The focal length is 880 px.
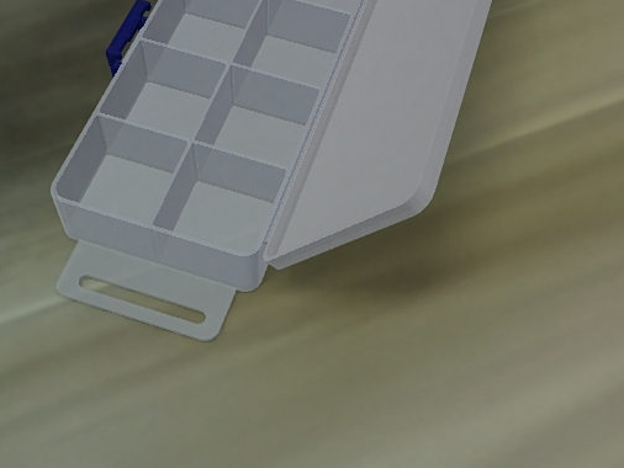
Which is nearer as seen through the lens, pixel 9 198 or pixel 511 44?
pixel 9 198

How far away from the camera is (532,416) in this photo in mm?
248

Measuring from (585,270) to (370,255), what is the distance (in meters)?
0.066

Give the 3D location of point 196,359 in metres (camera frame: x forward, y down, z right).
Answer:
(0.252, 0.036, -0.033)

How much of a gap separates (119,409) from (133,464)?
16 mm

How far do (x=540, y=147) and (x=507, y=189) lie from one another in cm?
2.2

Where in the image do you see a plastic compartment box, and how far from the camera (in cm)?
[285, 72], 30.7 cm

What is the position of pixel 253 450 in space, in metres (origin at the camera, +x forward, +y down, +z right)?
(0.239, 0.059, -0.016)

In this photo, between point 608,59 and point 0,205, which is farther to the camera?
point 608,59

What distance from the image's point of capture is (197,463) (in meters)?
0.237

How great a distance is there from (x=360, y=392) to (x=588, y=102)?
136 mm

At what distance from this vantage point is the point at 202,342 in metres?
0.255

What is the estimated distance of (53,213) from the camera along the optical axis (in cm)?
27.5

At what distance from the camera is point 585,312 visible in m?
0.266

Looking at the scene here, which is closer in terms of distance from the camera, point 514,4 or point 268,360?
point 268,360

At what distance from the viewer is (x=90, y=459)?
236mm

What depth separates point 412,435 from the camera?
0.244 meters

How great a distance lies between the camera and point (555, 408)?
250mm
